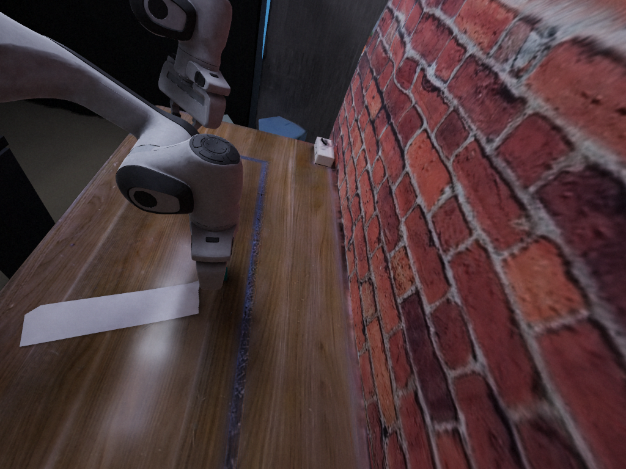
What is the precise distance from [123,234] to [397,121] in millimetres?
734

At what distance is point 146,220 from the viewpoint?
0.739 metres

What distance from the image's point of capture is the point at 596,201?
259 mm

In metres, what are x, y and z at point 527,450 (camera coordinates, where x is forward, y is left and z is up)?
(0.271, -0.210, -0.212)

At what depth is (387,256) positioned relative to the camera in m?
0.590

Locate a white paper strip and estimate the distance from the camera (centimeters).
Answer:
(59, 319), 53.9 centimeters

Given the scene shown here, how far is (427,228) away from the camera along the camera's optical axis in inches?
18.94

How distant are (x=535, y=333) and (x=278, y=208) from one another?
733mm

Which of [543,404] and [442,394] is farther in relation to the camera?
[442,394]

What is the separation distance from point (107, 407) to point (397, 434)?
49.5cm

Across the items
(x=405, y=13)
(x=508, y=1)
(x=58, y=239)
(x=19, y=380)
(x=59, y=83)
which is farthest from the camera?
(x=405, y=13)

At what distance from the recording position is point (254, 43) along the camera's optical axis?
6.262 feet

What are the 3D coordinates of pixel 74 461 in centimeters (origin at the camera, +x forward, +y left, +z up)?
(42.6, 36.7, -35.0)

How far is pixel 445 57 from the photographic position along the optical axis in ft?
1.768

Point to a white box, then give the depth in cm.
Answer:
(324,144), 115.0 cm

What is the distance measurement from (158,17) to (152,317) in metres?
0.587

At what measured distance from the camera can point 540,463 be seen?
257 mm

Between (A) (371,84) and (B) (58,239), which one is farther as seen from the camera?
(A) (371,84)

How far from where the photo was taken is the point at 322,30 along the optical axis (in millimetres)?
1907
